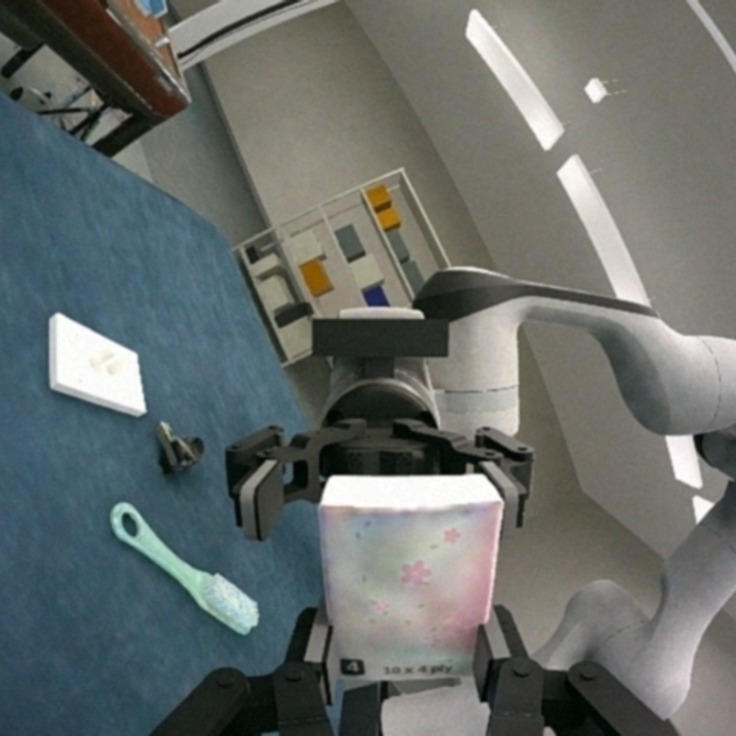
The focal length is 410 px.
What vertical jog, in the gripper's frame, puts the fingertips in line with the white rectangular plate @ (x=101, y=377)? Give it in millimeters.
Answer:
69 millimetres up
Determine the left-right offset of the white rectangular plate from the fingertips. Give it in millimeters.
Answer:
227 millimetres left
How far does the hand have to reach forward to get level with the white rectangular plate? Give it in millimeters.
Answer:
141 millimetres
